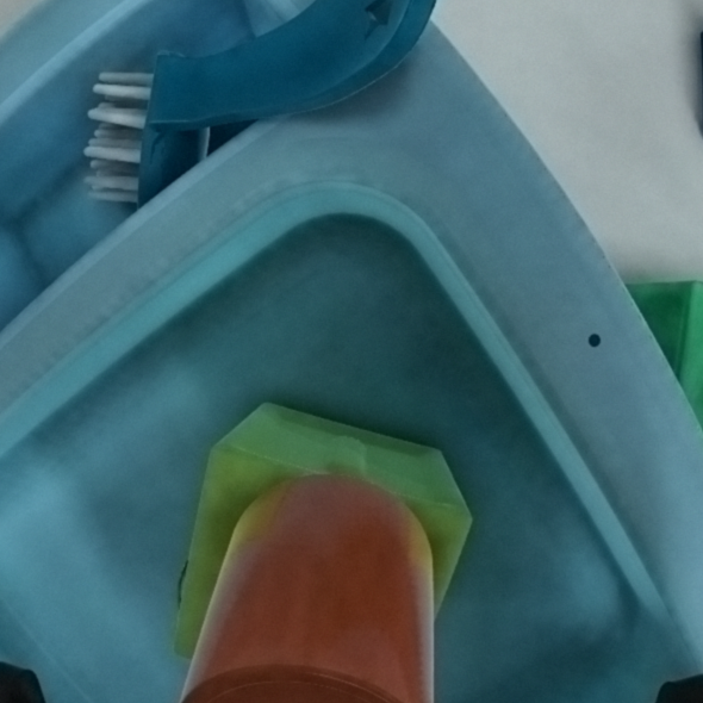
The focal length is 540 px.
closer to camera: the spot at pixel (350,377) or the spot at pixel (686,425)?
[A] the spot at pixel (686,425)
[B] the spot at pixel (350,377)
A
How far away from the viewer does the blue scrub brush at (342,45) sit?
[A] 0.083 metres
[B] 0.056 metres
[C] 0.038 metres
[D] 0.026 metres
A
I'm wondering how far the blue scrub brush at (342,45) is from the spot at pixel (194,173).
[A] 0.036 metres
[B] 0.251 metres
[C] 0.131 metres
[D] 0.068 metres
A
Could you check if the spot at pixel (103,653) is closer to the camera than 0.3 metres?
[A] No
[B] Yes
B
